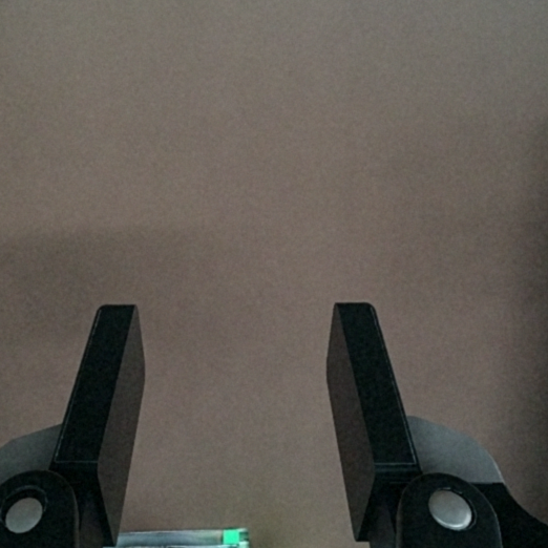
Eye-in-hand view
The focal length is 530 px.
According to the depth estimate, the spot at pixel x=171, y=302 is 14.4 inches from the camera.
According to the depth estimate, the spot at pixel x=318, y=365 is 15.6 inches from the camera.
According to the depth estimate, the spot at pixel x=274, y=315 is 14.8 inches from the camera.
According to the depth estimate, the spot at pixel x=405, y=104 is 12.6 inches from the camera.
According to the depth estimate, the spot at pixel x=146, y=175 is 12.9 inches from the camera.
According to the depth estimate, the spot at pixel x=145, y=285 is 14.2 inches from the camera.
